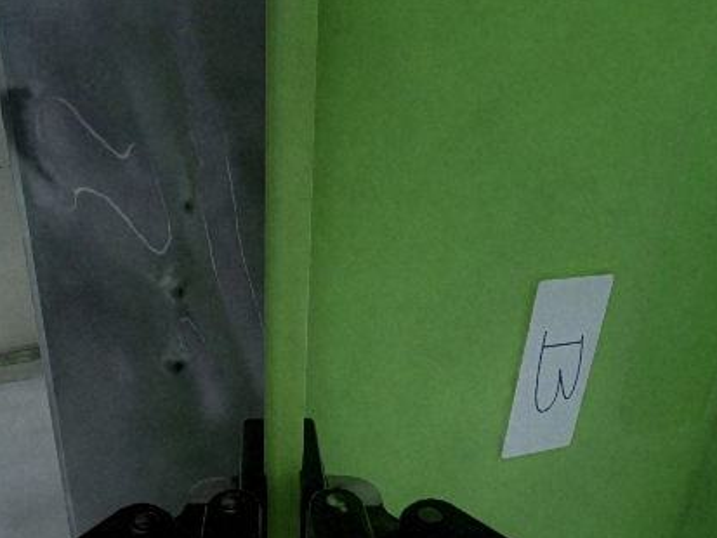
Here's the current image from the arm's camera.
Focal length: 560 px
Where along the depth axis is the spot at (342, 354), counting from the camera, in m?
0.183 m

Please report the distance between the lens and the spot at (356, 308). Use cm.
18.1 cm

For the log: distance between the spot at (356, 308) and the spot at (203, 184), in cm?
7.6 cm

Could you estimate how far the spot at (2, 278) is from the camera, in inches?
31.0 in

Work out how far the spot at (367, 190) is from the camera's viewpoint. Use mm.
174 mm

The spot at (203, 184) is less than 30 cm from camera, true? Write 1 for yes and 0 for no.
1

